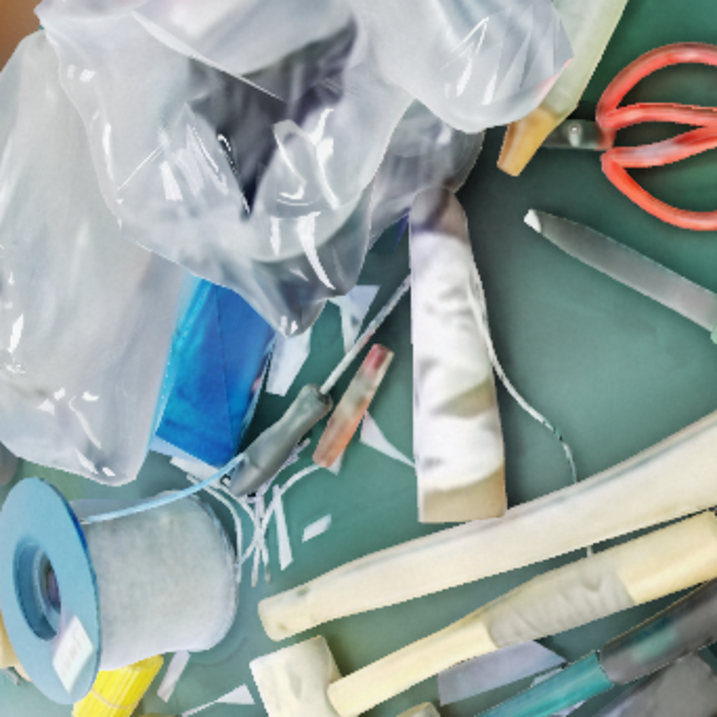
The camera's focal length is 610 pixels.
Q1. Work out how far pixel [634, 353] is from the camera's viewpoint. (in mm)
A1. Approximately 293 millimeters.

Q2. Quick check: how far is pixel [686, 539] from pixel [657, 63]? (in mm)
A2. Roughly 254 millimeters in a straight line.

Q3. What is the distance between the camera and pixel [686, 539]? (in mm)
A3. Maybe 238 millimeters.

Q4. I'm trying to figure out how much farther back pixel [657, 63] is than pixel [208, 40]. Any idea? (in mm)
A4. About 90 millimeters.

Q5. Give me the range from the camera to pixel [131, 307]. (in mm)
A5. It's roughly 325 millimeters from the lens.

